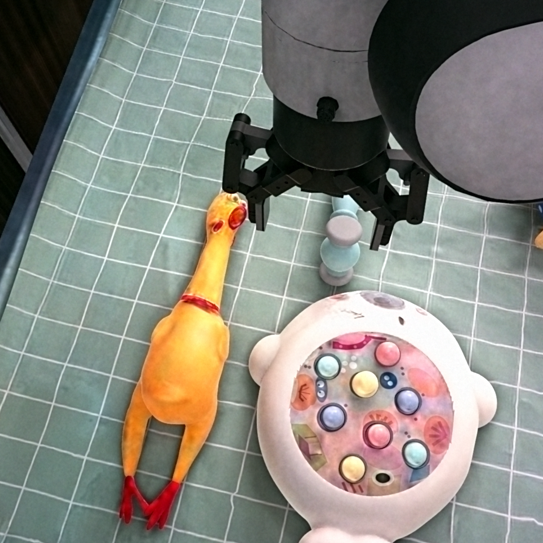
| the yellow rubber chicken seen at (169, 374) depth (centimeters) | 51.0 |
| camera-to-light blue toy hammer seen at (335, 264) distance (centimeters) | 57.4 |
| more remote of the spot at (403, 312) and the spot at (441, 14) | spot at (403, 312) |
